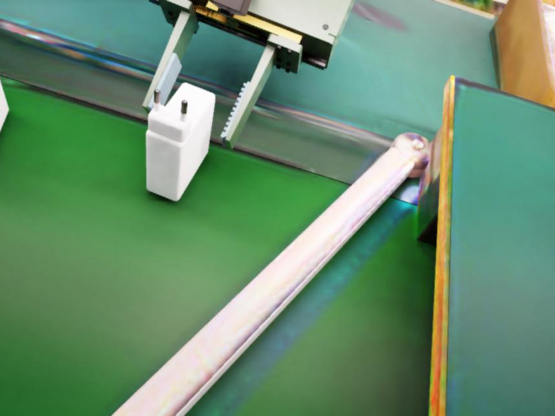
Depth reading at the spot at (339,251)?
~37 centimetres
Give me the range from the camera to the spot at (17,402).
~27 centimetres
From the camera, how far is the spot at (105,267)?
~32 centimetres
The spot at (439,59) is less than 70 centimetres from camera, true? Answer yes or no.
Yes
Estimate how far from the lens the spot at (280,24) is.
~36 centimetres
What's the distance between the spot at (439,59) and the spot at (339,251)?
~30 centimetres
